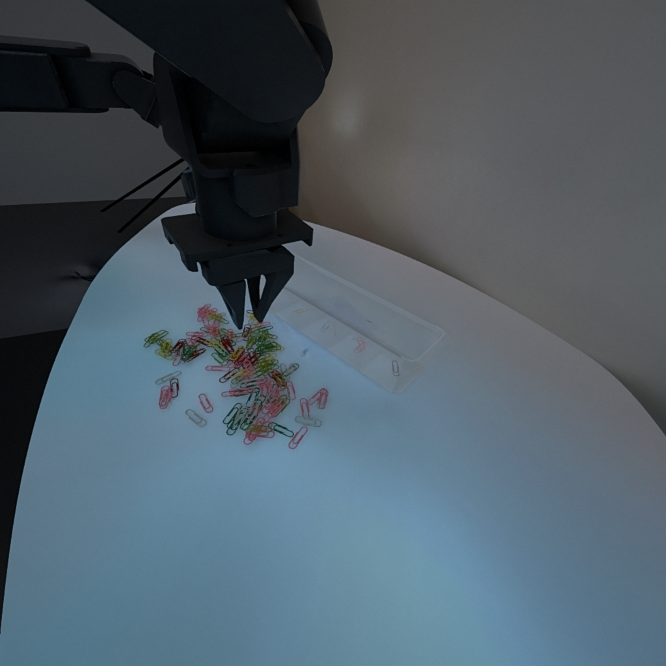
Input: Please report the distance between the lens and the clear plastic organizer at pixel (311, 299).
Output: 43.4 cm or so.
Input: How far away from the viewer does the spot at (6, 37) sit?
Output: About 42.2 cm.
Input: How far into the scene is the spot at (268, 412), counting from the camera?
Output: That's 33.3 cm.
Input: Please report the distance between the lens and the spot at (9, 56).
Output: I'd say 41.2 cm.
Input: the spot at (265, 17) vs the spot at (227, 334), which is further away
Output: The spot at (227, 334).
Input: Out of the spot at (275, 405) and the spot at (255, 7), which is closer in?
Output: Pretty sure it's the spot at (255, 7).
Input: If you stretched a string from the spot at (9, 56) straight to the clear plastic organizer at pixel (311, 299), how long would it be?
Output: About 50.0 cm apart.
